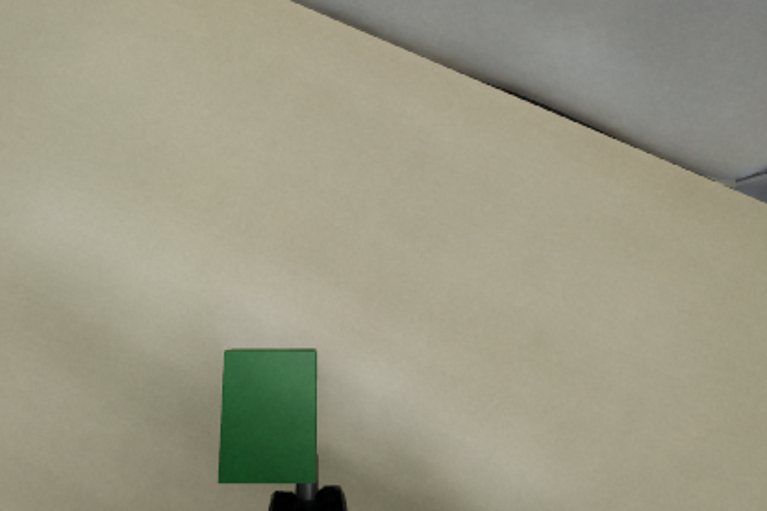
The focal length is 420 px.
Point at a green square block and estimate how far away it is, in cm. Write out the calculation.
Location: (269, 376)
Opposite edges: (219, 460), (318, 460)
Span in pixels = 318 − 219 = 99 px
Physical span ≈ 2.3 cm
Depth = focal length × physical span / span in pixels = 420 × 2.3 / 99 = 9.8 cm
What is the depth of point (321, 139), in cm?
23.6
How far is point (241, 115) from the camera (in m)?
0.24
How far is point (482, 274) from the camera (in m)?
0.22
